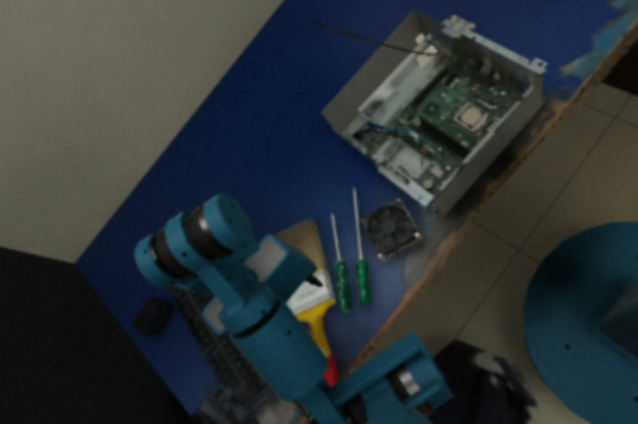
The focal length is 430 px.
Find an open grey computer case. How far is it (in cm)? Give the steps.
Pixel: (465, 136)
Edges: (376, 170), (491, 41)
Size in the image = √((491 - 376)² + (170 - 41)²) = 173 px
True size ≈ 30.0 cm
Depth = focal length × true size / size in the image = 430 × 30.0 / 173 = 74.6 cm
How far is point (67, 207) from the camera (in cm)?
96.6
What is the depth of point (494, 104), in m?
0.801
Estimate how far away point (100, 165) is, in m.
0.972
